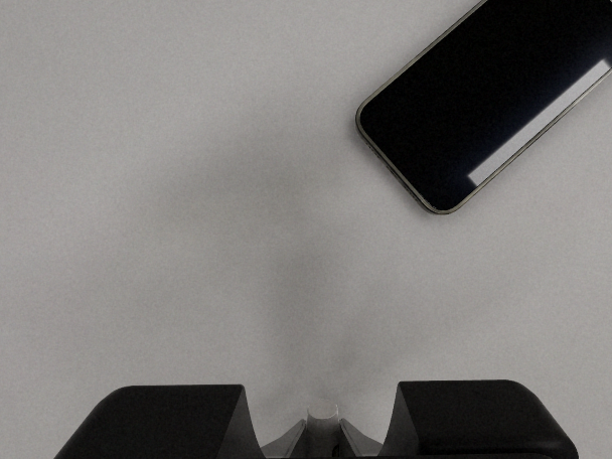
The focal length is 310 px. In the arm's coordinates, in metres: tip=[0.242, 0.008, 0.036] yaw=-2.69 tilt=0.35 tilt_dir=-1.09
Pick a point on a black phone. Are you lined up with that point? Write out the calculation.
Black phone: pixel (488, 106)
Where the gripper would land: (322, 398)
Error right in the picture: about 0.087 m
Error up in the picture: about 0.151 m
Picture right, in the arm's axes = (cos(yaw), sin(yaw)) = (cos(-2.69), sin(-2.69)) = (-0.900, -0.436)
Picture up, in the arm's axes = (-sin(yaw), cos(yaw)) = (0.436, -0.900)
Move = error right * picture right + error up * picture up = 0.087 * (-0.900, -0.436) + 0.151 * (0.436, -0.900) = (-0.012, -0.174) m
Goal = tip + move = (0.242, 0.008) + (-0.012, -0.174) = (0.230, -0.166) m
Length of the move = sqrt((-0.012)^2 + (-0.174)^2) = 0.174 m
Lined up (within 0.02 m)? 0.174 >= 0.02, so no
